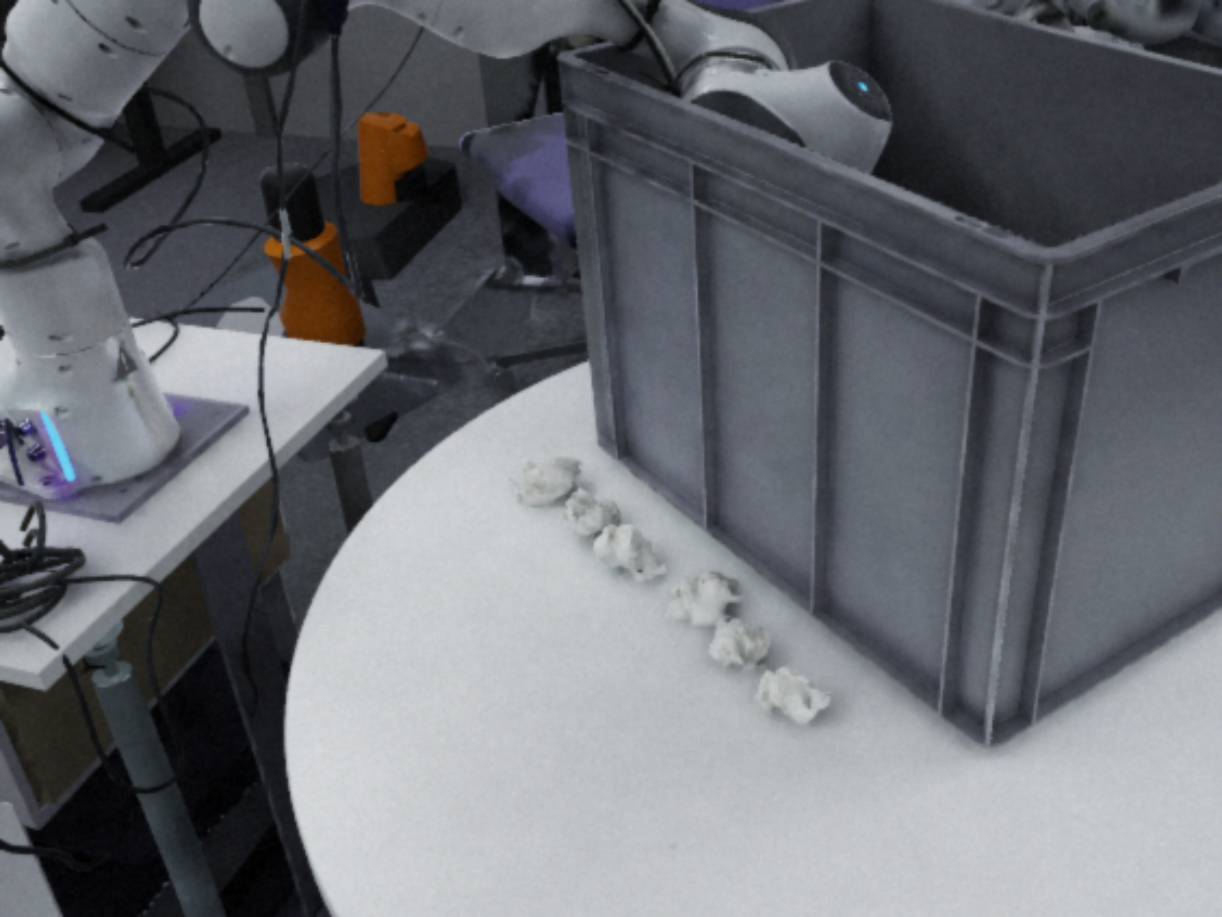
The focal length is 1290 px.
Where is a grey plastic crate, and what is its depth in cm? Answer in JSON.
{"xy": [1028, 482], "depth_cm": 89.8}
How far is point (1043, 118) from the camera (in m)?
1.225
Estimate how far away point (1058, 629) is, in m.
1.022
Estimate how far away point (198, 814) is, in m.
1.700
